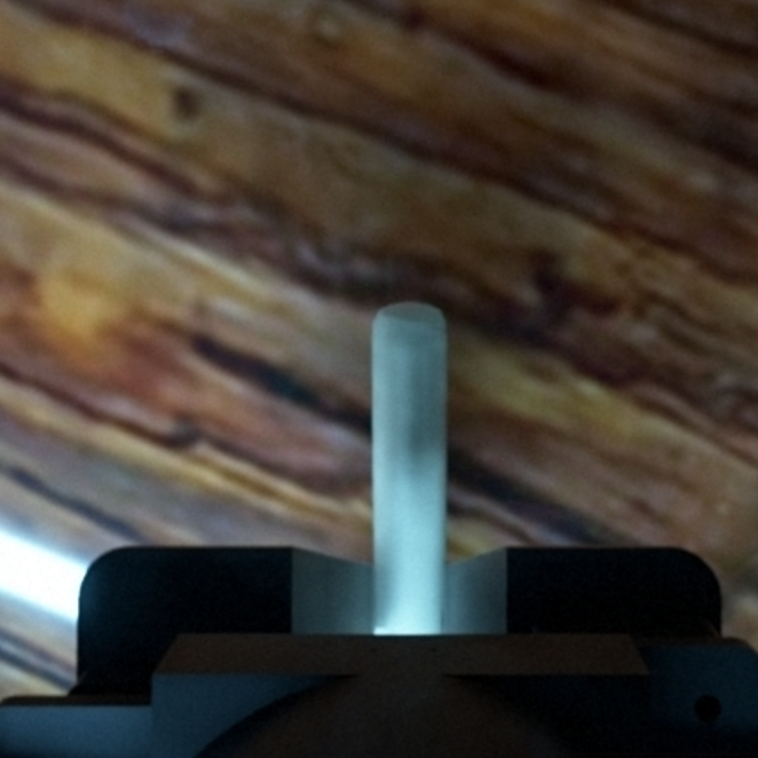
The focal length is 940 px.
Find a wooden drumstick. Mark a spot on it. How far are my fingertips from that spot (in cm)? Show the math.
Where the fingertips would meet: pixel (417, 587), depth ≈ 19.6 cm
Wooden drumstick: pixel (418, 474), depth ≈ 17.9 cm
Forward = object depth - fingertip depth = 17.9 - 19.6 = -1.7 cm
Right of the fingertips ≈ 0.0 cm
Down from the fingertips ≈ -2.7 cm
Distance = √(forward² + right² + down²) = √((-1.7)² + 0.0² + (-2.7)²) = 3.2 cm
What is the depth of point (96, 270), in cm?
20.6
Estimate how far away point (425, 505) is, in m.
0.18
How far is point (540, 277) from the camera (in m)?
0.20
